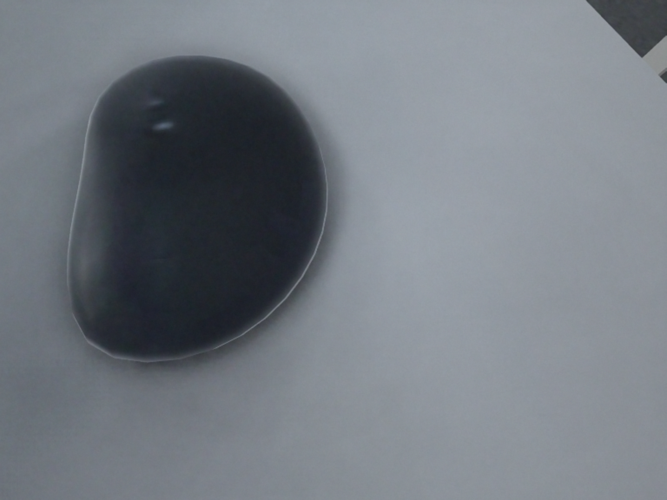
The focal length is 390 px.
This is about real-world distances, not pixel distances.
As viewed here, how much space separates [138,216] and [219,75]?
52 millimetres

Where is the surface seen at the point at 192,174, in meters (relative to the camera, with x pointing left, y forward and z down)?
(0.034, 0.094, -0.018)

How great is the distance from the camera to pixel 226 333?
0.322 ft

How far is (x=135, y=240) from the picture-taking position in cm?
8.8

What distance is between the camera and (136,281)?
87 millimetres

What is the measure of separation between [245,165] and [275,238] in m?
0.02

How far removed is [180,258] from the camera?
8.9 cm

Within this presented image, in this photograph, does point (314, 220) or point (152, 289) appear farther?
point (314, 220)

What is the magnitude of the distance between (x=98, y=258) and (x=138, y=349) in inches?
0.91

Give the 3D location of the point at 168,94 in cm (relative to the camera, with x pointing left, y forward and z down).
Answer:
(4.4, 10.5, -4.2)

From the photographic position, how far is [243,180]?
98 millimetres

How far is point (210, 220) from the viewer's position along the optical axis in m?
0.09

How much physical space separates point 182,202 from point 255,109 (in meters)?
0.04

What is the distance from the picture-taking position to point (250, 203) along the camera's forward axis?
0.10 m

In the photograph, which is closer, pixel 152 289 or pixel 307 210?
pixel 152 289

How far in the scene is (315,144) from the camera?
0.408 feet
